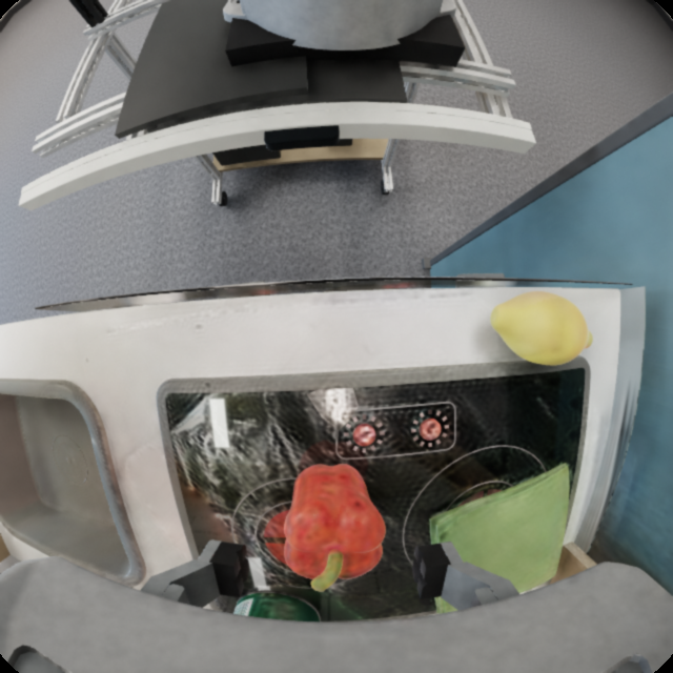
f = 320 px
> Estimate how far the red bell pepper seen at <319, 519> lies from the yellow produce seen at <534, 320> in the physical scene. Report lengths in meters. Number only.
0.134
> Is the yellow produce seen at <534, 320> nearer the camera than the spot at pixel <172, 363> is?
Yes
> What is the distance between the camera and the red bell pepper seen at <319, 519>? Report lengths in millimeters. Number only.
118
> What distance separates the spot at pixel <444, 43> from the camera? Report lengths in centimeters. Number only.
14.9
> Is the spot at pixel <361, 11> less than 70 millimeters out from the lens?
No
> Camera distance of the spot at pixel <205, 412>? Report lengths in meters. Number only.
0.165
